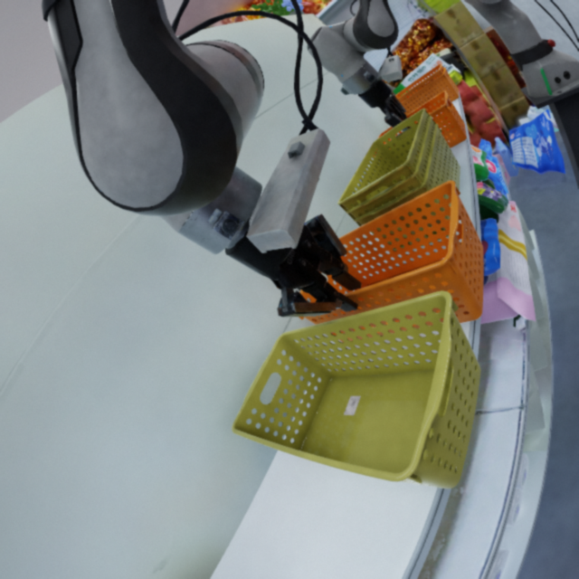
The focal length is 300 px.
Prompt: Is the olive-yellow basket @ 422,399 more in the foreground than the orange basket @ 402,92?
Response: yes

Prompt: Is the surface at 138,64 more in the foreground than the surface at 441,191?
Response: yes

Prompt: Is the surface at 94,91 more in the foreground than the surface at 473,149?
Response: yes

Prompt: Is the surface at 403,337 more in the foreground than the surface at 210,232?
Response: no

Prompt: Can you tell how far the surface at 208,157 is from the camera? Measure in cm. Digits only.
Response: 13.2

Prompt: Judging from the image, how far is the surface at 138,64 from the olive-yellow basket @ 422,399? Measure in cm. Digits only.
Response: 38.2

